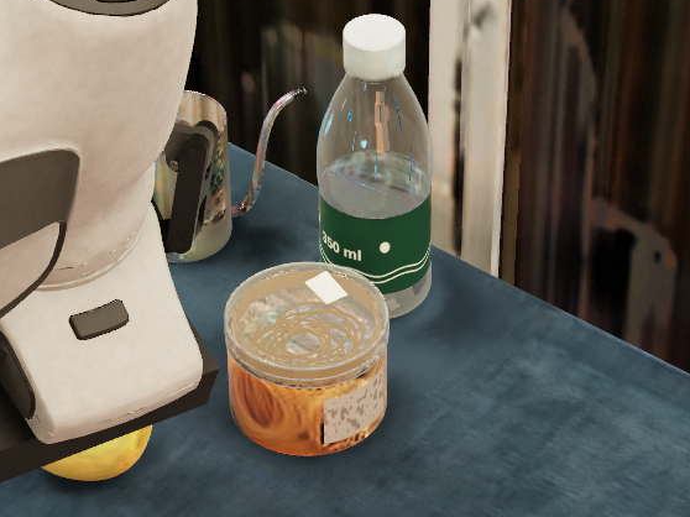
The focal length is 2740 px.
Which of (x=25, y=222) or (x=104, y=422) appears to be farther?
(x=104, y=422)

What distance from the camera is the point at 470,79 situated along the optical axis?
1.551 metres

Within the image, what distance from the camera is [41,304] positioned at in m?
0.952

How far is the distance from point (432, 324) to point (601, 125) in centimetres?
17.9

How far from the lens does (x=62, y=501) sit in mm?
1365

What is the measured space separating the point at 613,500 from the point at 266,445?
178 mm

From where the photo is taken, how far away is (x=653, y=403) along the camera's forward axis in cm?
141.5

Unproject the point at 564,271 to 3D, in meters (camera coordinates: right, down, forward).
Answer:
(0.131, 0.008, 1.641)

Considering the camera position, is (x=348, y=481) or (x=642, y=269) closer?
(x=348, y=481)

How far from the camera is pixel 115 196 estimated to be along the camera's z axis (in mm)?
930

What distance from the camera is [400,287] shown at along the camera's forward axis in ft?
4.763

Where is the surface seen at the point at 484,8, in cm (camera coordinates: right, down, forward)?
(7.7, -13.8, 151.5)

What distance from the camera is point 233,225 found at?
1.532 metres

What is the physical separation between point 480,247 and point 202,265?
7.79 inches

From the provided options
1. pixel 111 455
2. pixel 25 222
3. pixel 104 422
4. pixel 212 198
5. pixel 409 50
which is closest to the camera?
pixel 25 222

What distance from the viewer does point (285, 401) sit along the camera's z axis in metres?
1.366

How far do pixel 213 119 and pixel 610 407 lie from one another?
273mm
